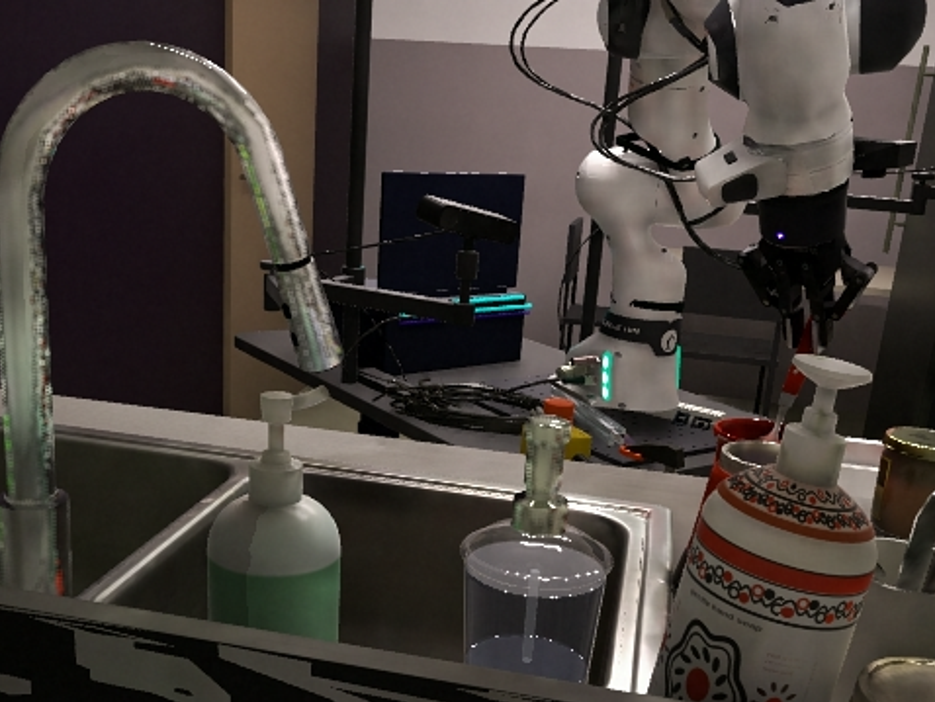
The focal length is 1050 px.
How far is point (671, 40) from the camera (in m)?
1.275
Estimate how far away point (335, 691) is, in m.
0.527
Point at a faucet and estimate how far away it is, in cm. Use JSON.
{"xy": [63, 88], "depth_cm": 61.2}
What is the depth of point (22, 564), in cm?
66.0
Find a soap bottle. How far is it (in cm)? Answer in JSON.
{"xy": [298, 550], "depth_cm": 60.0}
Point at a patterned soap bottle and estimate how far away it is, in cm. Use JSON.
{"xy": [793, 566], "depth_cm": 48.4}
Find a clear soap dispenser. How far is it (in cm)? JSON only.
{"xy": [527, 597], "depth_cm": 56.4}
